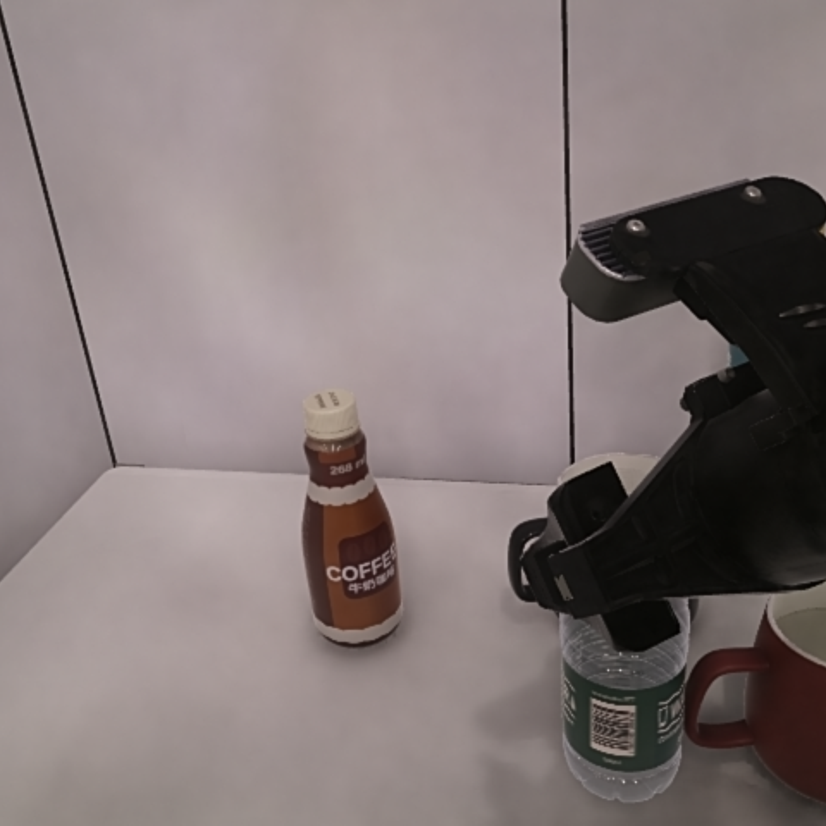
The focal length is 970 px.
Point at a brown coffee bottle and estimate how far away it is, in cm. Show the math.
Position in the image: (351, 585)
Edges: (301, 542), (393, 530)
Apparent size = √((393 - 301)² + (542 - 530)²) = 93 px
Real size ≈ 5.7 cm
Distance from the camera = focal length × real size / apparent size = 970 × 5.7 / 93 = 59.5 cm
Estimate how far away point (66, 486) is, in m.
0.823
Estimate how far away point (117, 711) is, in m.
0.592
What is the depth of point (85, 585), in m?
0.714
